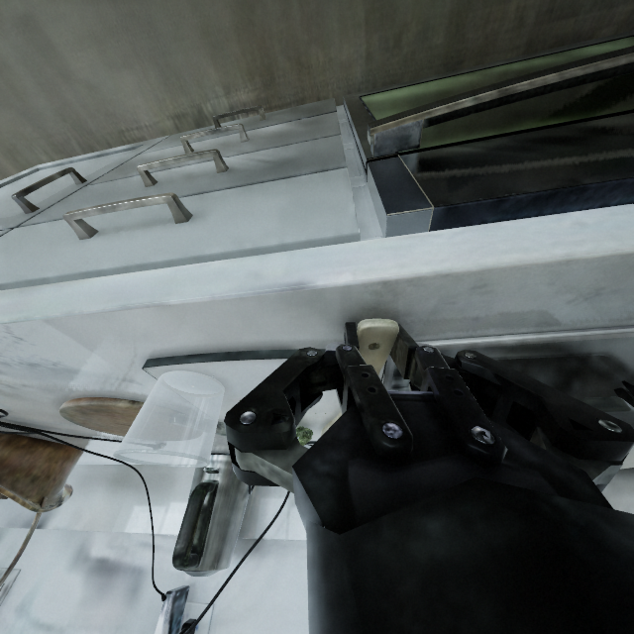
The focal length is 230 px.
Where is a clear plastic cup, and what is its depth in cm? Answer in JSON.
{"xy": [187, 415], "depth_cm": 18.3}
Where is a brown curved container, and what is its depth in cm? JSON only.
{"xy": [41, 471], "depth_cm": 45.7}
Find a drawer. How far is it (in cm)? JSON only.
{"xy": [291, 129], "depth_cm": 50.1}
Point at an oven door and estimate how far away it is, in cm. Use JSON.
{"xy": [530, 78], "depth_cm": 23.5}
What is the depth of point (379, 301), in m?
0.149
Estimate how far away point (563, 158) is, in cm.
20.5
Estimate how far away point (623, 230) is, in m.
0.126
